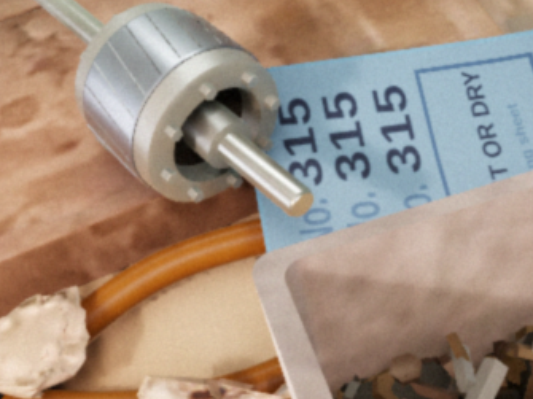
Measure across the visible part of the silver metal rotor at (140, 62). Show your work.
Real size ≈ 4.0 cm
Endpoints: (86, 121), (189, 11)
Size in the image = √((189 - 86)² + (121 - 11)²) = 151 px
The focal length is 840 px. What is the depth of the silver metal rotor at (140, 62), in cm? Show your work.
Depth = focal length × real size / size in the image = 840 × 4.0 / 151 = 22.3 cm
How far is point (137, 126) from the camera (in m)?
0.21
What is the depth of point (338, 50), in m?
0.26
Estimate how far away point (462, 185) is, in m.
0.24
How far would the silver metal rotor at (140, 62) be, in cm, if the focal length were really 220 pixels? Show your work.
Depth = focal length × real size / size in the image = 220 × 4.0 / 151 = 5.8 cm
